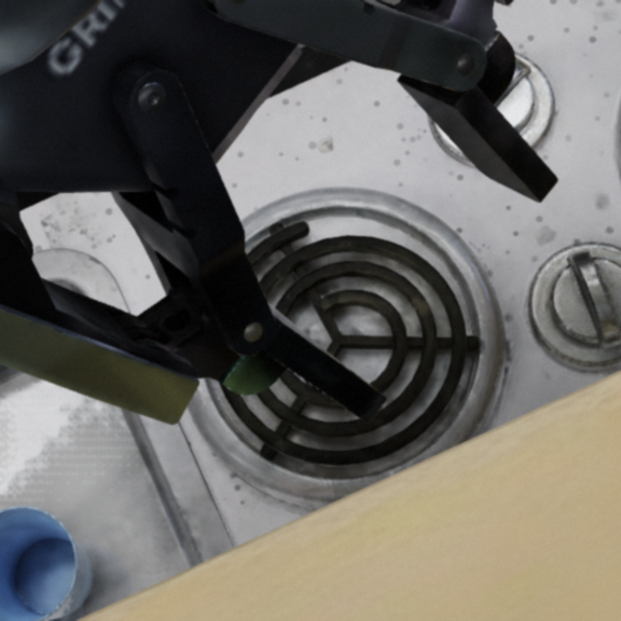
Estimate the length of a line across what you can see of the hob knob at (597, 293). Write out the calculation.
Physical span: about 3.6 cm
Opposite edges: (574, 340), (614, 261)
Apparent span = sqrt((614 - 574)^2 + (340 - 261)^2) = 89 px
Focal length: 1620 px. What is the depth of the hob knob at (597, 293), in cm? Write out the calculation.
Depth = focal length * physical span / apparent span = 1620 * 3.6 / 89 = 65.5 cm
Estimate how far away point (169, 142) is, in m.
0.284
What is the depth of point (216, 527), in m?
0.658
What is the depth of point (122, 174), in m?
0.296
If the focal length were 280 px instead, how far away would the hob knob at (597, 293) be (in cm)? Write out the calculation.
Depth = focal length * physical span / apparent span = 280 * 3.6 / 89 = 11.3 cm
